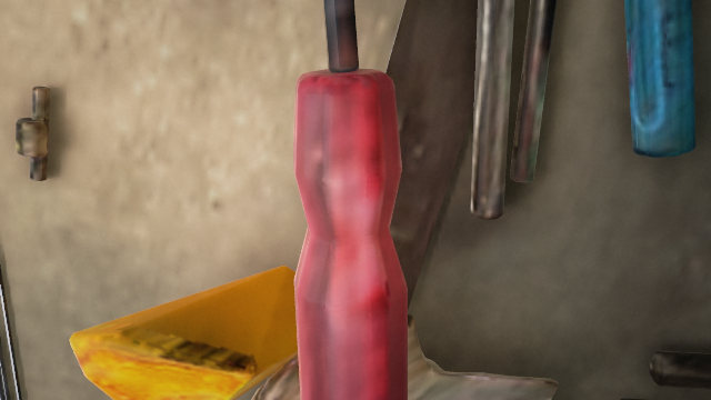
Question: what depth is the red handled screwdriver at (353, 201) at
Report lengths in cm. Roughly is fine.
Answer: 12

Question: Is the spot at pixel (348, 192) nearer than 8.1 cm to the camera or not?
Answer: nope

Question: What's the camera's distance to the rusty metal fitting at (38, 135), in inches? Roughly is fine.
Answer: 10

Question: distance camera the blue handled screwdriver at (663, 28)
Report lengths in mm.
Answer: 236

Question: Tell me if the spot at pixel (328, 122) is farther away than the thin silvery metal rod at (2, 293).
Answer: nope

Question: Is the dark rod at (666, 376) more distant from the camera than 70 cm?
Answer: nope

